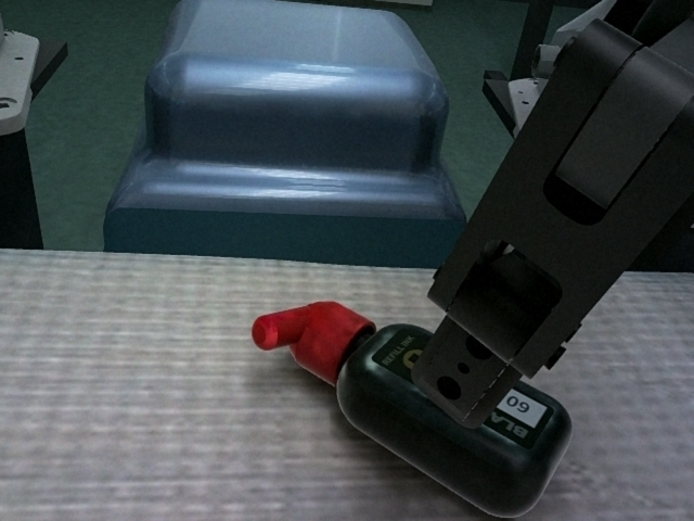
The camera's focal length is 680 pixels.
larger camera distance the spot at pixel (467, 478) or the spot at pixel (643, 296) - The spot at pixel (643, 296).
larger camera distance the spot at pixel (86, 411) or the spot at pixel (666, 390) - The spot at pixel (666, 390).
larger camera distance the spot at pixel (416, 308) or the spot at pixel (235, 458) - The spot at pixel (416, 308).
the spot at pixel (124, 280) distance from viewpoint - 0.300 m.
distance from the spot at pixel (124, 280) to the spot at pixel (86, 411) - 0.077 m.
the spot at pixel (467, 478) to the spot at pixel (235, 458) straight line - 0.077 m.
